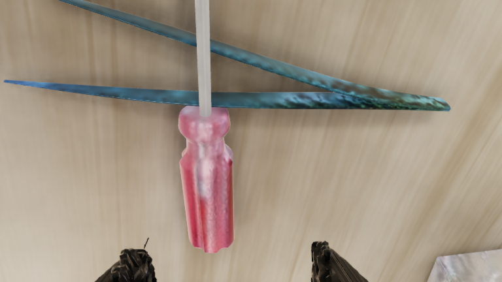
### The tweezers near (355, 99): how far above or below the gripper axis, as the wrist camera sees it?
up by 0.023 m

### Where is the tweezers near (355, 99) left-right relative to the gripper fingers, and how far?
right by 0.036 m

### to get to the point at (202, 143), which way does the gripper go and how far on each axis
left by 0.007 m, up by 0.018 m, forward by 0.027 m

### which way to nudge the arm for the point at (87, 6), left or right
left

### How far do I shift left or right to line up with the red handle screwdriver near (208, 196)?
left by 0.007 m

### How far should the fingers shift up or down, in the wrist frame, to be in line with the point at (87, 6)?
up by 0.053 m

